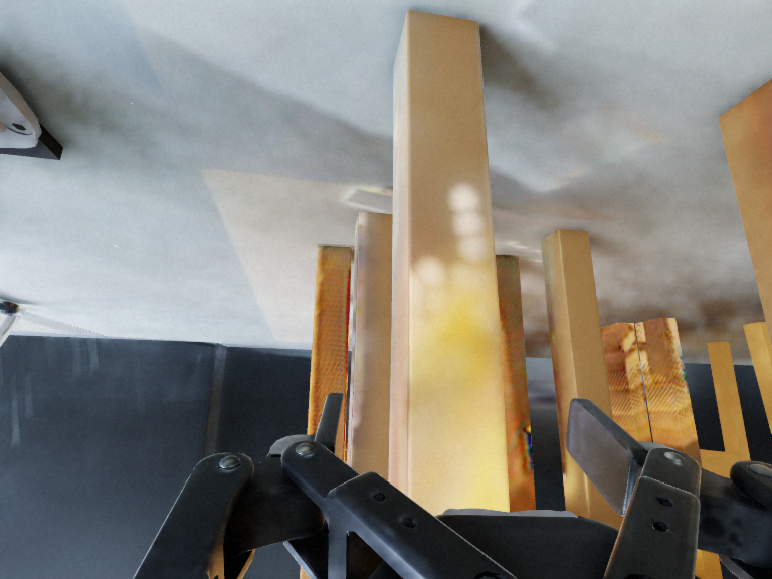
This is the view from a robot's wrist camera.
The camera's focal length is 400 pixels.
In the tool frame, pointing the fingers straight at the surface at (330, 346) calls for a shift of 9.6 centimetres to the left and 9.2 centimetres down.
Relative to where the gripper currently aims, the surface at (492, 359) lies 1.9 centimetres to the right and 1.5 centimetres up.
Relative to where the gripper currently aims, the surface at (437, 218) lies 0.2 centimetres to the left and 7.5 centimetres up.
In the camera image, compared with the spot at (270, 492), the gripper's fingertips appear higher.
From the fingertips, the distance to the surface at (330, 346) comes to 38.1 centimetres.
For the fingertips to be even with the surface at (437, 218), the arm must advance 3.6 centimetres.
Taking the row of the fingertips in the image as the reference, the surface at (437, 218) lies above it.
